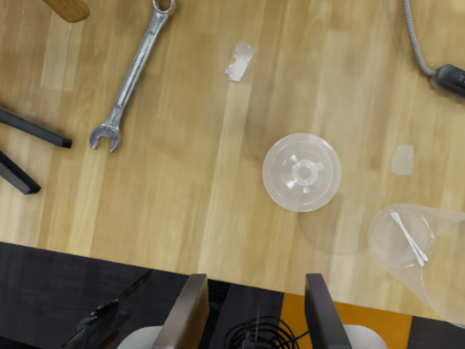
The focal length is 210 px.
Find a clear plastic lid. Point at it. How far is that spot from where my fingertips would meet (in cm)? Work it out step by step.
Where the fingertips would meet: at (256, 291), depth ≈ 10.3 cm
Clear plastic lid: at (295, 157), depth ≈ 24.1 cm
Ahead = object depth − fingertip depth = 24.1 − 10.3 = 13.8 cm
Right of the fingertips ≈ 4.0 cm
Down from the fingertips ≈ -7.5 cm
Straight-line distance = √(ahead² + right² + down²) = √(13.8² + 4.0² + (-7.5)²) = 16.2 cm
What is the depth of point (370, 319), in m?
1.01
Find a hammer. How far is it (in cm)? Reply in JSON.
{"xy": [65, 7], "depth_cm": 19.2}
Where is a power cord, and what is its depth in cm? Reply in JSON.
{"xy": [462, 84], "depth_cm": 24.4}
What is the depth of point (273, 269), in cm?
26.5
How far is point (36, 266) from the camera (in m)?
1.01
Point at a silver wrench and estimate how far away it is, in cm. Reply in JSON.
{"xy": [116, 113], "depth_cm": 25.7}
